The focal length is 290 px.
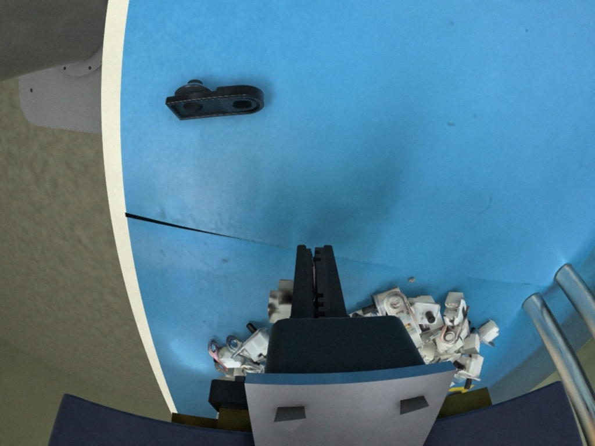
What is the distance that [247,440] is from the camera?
0.164 ft

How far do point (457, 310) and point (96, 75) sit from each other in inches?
31.19

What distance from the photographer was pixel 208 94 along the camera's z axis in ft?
0.375

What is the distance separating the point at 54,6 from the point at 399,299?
0.658 metres

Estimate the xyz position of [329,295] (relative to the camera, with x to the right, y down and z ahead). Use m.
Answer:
(0.011, 0.026, 0.101)

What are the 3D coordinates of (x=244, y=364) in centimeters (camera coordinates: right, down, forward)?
(-4.8, 12.7, 23.8)

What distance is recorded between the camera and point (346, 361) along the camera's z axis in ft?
0.121

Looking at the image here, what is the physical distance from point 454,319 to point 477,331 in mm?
65

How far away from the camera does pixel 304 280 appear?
107 mm

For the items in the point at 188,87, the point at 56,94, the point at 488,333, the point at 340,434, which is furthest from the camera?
the point at 56,94

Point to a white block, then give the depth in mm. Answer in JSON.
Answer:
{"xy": [260, 340], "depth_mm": 220}

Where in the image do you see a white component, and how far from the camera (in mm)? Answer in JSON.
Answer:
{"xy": [455, 318], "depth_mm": 195}

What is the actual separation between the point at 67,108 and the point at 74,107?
2.9 cm

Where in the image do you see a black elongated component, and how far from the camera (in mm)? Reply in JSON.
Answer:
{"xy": [202, 99], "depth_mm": 115}

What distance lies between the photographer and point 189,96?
0.114m

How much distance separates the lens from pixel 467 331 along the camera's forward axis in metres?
0.223

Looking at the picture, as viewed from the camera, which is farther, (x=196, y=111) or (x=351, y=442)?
(x=196, y=111)

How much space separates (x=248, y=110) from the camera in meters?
0.133

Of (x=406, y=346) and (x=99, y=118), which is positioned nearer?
(x=406, y=346)

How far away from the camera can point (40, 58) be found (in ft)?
1.022
